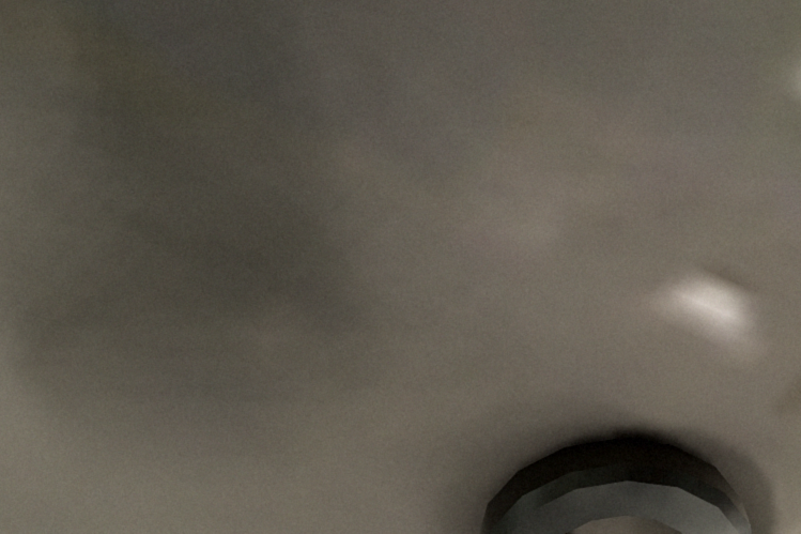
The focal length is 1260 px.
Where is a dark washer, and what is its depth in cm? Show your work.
Position in the image: (625, 486)
Opposite edges: (504, 485), (730, 485)
Apparent span = 730 − 504 = 226 px
True span ≈ 1.9 cm
Distance from the camera = focal length × true span ÷ apparent span = 1260 × 1.9 ÷ 226 = 10.6 cm
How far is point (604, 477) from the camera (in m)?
0.105
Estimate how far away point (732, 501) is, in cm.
10.7
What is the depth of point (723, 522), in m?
0.107
